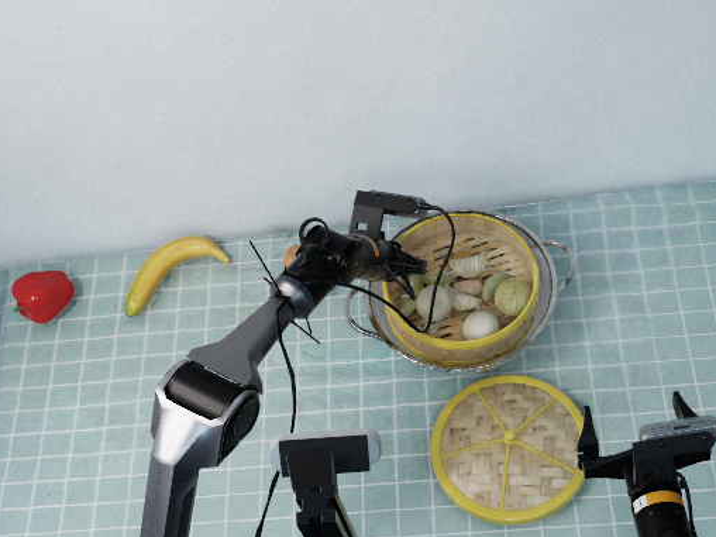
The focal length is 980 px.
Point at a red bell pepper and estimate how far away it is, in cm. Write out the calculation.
Location: (45, 293)
Opposite edges: (13, 297), (72, 297)
Apparent size = 72 - 13 = 59 px
Real size ≈ 8.6 cm
Distance from the camera = focal length × real size / apparent size = 980 × 8.6 / 59 = 142.8 cm
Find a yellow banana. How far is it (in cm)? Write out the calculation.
Location: (174, 257)
Opposite edges: (127, 293), (214, 243)
Apparent size = √((214 - 127)² + (293 - 243)²) = 100 px
Real size ≈ 15.5 cm
Distance from the camera = focal length × real size / apparent size = 980 × 15.5 / 100 = 151.9 cm
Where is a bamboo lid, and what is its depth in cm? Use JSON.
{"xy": [501, 441], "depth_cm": 133.5}
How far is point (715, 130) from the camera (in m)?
1.45
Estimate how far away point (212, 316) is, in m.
1.52
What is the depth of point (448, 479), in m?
1.34
